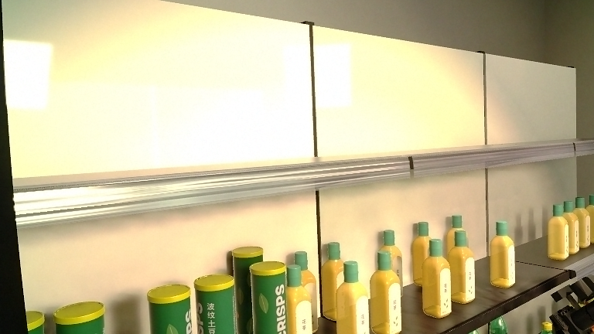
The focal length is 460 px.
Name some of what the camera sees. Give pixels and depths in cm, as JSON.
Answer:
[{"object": "tea bottle", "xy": [459, 260], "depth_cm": 128.4}, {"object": "green chip can", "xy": [276, 311], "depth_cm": 87.8}]

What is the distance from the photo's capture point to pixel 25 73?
79.9cm

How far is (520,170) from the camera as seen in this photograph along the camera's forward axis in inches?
75.84

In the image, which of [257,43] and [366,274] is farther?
[366,274]

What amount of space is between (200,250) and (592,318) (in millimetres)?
1131

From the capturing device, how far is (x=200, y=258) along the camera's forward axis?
101.5cm

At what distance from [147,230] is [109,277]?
113 millimetres

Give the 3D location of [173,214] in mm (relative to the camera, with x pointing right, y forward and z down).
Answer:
(-260, 974, 100)

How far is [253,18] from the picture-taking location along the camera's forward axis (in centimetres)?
109.0

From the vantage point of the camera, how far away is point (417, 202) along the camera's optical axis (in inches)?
58.98

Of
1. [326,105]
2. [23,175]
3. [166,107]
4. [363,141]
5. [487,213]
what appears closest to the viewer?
[23,175]

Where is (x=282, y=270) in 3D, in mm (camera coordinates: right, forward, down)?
(-27, 885, 198)

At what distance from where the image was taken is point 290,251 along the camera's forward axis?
3.847 ft

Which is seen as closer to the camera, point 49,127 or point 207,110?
point 49,127

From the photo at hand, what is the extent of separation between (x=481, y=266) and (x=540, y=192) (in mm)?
628

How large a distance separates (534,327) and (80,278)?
1927mm

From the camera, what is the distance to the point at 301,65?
1184mm

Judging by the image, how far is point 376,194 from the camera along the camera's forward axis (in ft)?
4.50
